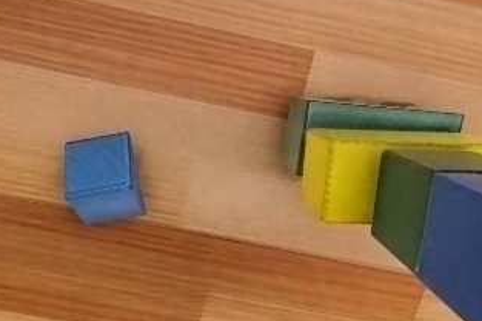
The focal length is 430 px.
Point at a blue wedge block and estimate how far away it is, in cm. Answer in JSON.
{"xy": [97, 192], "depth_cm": 17.7}
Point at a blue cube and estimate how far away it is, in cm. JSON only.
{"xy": [456, 236], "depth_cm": 9.5}
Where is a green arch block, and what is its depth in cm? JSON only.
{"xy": [341, 114], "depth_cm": 16.0}
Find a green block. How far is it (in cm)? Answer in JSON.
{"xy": [393, 187], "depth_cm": 12.5}
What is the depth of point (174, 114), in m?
0.19
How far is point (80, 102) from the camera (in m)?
0.19
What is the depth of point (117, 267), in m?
0.21
